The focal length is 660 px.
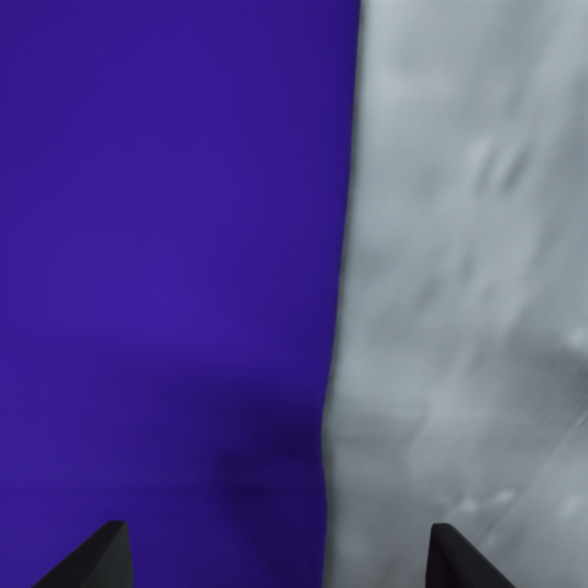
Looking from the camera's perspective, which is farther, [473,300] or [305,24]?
[473,300]

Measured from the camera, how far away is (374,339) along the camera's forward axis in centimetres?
13.3

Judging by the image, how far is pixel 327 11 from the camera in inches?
4.07

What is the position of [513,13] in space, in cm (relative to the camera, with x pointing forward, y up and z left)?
(10.9, 4.6, -3.6)

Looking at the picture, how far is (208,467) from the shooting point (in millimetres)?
138

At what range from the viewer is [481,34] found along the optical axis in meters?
0.110

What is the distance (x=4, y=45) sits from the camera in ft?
0.346

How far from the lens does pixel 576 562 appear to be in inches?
6.15

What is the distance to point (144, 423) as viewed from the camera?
13.4cm

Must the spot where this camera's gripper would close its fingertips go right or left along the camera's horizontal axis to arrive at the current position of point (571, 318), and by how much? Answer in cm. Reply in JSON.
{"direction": "right", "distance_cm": 5.7}

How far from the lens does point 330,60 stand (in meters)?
0.106

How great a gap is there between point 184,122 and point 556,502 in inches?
4.53

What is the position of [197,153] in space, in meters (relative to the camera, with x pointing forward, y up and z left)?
(0.112, 0.024, 0.016)

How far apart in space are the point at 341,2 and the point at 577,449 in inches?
4.09

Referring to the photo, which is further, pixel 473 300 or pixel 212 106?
pixel 473 300

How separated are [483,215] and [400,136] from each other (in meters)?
0.022

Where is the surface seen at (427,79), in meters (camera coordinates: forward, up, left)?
(0.113, 0.037, -0.023)

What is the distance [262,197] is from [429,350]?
47 mm

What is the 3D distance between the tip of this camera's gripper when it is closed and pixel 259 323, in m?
0.040

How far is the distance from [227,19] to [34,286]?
0.059 metres

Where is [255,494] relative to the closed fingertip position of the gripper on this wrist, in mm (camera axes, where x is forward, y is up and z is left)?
(34, -1, 6)

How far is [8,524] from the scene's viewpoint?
144 millimetres

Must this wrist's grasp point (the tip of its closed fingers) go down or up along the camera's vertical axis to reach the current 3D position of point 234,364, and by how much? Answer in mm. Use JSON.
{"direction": "up", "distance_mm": 28}

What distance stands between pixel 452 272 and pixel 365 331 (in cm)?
2.1
